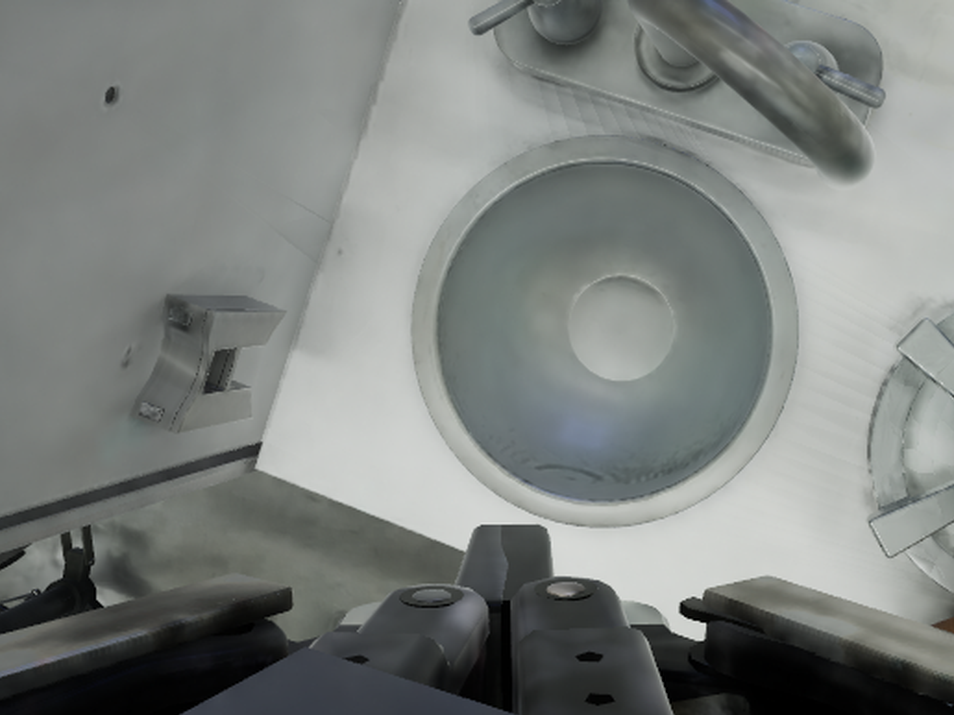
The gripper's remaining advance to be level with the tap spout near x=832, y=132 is 24.2 centimetres.
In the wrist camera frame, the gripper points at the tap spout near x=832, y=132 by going up.
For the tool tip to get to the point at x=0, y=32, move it 12.9 centimetres left, 9.2 centimetres up and 16.2 centimetres forward.
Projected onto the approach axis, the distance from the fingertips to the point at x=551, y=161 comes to 40.8 centimetres.
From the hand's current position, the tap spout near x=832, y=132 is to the right.
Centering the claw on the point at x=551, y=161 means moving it 0.4 centimetres right and 6.1 centimetres up.
